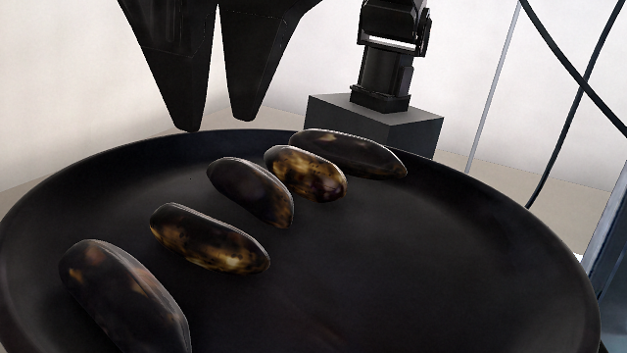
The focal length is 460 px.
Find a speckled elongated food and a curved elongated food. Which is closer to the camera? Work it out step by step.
Speckled elongated food: at (314, 179), depth ≈ 29.5 cm
Curved elongated food: at (219, 245), depth ≈ 21.7 cm
Compare the depths: 21.7 < 29.5
Answer: curved elongated food
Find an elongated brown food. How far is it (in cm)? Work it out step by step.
Position in the image: (236, 176)
Edge pixels: (241, 206), (266, 170)
Span in pixels = √((266 − 241)² + (206 − 170)²) = 44 px
Physical span ≈ 2.7 cm
Distance = focal length × physical span / span in pixels = 460 × 2.7 / 44 = 28.2 cm
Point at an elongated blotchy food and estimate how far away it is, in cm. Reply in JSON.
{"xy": [129, 297], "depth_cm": 17.0}
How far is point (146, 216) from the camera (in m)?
0.268
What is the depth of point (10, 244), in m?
0.205
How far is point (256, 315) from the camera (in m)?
0.201
